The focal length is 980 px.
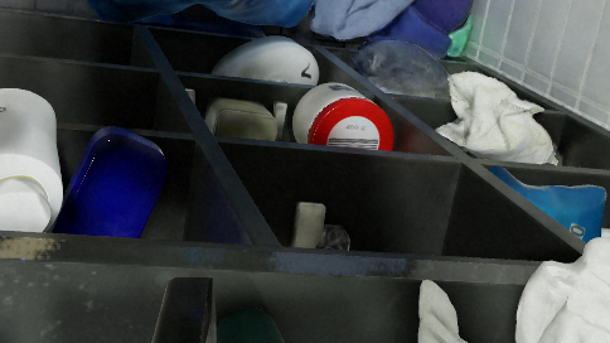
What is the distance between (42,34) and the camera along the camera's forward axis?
1.300 metres

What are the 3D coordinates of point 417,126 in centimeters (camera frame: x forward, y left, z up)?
(103.5, -11.7, 4.6)

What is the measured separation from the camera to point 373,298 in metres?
0.607

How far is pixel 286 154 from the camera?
0.876 m

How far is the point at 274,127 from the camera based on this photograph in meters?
1.063

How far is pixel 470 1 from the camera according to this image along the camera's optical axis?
1.524m

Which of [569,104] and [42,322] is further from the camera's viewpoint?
[569,104]

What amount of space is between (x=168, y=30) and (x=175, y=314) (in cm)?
123.5

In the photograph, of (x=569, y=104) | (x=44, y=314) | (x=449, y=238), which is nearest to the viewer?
(x=44, y=314)

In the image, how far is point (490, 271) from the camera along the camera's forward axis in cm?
64.7

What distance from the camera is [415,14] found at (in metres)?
1.464

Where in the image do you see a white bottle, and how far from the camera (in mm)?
[14, 130], 673 mm

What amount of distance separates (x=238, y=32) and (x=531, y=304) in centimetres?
88.1

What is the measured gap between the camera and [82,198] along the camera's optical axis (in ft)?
2.652

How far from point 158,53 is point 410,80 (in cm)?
40.3

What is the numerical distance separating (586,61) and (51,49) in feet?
2.271

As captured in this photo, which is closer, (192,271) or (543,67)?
(192,271)

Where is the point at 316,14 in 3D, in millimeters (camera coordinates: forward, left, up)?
(1429, -17, 225)
